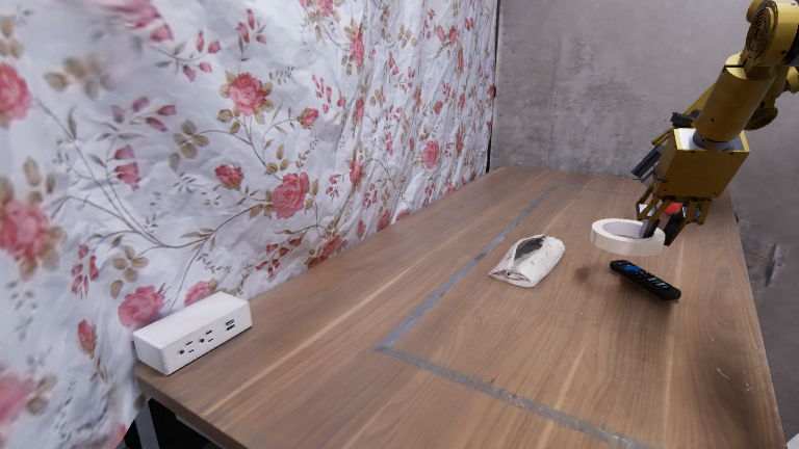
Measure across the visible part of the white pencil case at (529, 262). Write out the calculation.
Actual size ≈ 8.6 cm
Edges: (510, 246), (546, 276)
Size in the image = sqrt((546 - 510)^2 + (276 - 246)^2) = 47 px
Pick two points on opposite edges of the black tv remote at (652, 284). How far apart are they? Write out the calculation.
Actual size ≈ 13.9 cm
Edges: (611, 260), (677, 299)
Size in the image = sqrt((677 - 611)^2 + (299 - 260)^2) = 77 px
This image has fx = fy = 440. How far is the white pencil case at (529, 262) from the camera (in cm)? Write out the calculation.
Depth = focal length * actual size / size in the image = 440 * 8.6 / 47 = 80.5 cm
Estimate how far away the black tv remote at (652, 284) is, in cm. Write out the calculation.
Depth = focal length * actual size / size in the image = 440 * 13.9 / 77 = 79.4 cm
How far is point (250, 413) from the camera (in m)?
0.518
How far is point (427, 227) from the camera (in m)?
1.104
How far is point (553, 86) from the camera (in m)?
1.599
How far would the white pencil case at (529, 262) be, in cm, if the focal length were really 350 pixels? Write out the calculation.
Depth = focal length * actual size / size in the image = 350 * 8.6 / 47 = 64.0 cm
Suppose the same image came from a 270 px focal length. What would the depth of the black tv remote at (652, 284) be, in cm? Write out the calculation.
Depth = focal length * actual size / size in the image = 270 * 13.9 / 77 = 48.7 cm
